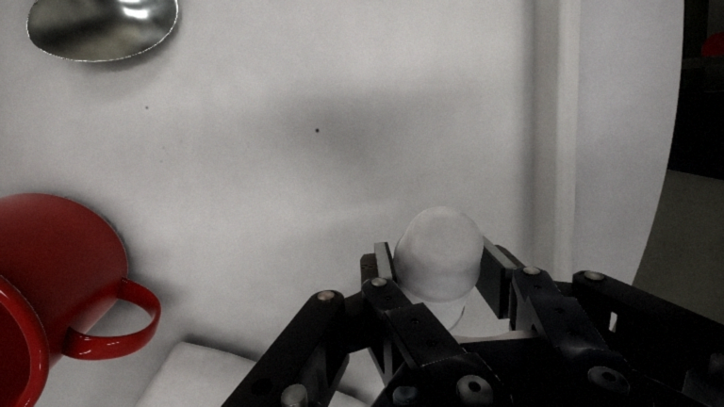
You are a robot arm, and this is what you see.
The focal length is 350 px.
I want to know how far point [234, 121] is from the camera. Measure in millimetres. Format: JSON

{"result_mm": 194}

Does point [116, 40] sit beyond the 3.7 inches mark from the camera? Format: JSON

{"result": true}

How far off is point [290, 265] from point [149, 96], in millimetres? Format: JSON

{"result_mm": 123}

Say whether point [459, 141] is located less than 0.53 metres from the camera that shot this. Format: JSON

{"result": true}

